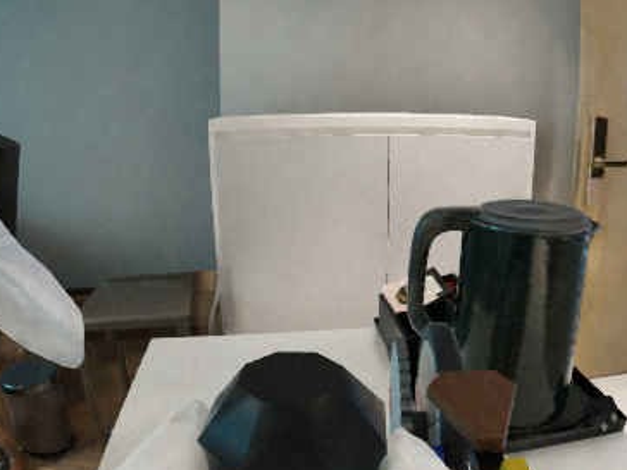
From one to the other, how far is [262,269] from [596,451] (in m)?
1.419

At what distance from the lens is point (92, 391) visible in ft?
5.438

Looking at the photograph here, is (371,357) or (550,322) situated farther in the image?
(371,357)

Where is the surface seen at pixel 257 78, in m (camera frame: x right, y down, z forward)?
(-0.215, -0.591, 1.964)

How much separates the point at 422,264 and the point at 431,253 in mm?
1339

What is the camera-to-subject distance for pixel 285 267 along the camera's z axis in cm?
183.1

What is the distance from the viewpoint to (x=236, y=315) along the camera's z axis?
6.109 feet

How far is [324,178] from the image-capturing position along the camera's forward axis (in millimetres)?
1763

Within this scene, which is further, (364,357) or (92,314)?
(92,314)

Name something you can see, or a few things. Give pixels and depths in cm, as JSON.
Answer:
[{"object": "black kettle tray", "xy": [548, 438], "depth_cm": 51.0}, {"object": "knob", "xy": [298, 427], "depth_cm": 7.2}, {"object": "trash bin", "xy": [47, 408], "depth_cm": 173.3}, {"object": "black electric kettle", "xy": [507, 274], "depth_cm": 49.1}]

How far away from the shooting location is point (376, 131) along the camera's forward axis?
5.756 ft

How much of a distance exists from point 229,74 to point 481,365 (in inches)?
66.13

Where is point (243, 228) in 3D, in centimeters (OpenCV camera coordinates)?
(-23.3, -2.4, 178.5)

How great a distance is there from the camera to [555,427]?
1.738ft

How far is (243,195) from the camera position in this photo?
175.8 centimetres

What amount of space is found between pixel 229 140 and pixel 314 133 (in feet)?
0.903

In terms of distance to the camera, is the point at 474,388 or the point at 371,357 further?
the point at 371,357

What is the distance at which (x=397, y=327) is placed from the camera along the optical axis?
69.9cm
